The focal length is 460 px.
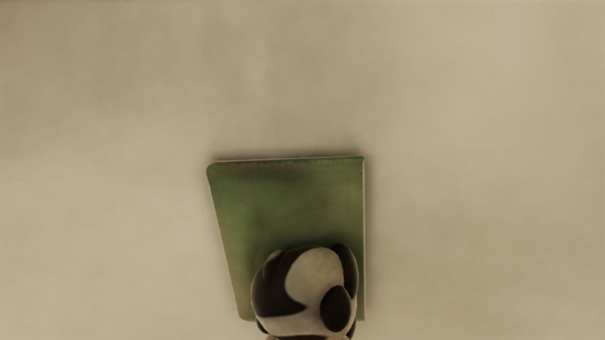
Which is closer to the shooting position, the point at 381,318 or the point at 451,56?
the point at 451,56

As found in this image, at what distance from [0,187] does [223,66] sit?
3.12 inches

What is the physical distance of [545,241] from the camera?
0.149 metres

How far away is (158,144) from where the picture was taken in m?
0.127

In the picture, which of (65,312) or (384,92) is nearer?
(384,92)

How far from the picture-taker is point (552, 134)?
126 mm

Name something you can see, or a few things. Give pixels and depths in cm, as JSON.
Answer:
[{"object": "black white panda figurine", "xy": [317, 279], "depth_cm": 12.3}]

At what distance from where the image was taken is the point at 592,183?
0.445ft

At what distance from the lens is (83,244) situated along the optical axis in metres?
0.148

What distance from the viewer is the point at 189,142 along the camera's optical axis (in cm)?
12.7

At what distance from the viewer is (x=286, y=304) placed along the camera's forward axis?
0.123m

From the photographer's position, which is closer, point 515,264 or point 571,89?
point 571,89

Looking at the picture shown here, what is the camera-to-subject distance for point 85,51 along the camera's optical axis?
11.2cm

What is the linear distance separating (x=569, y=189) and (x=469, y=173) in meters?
0.032

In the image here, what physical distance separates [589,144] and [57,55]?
0.470 feet

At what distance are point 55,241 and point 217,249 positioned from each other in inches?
2.05

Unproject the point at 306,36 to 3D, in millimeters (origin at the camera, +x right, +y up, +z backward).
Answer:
(1, 32, -110)

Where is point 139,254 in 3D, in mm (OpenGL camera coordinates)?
(-54, -28, -151)
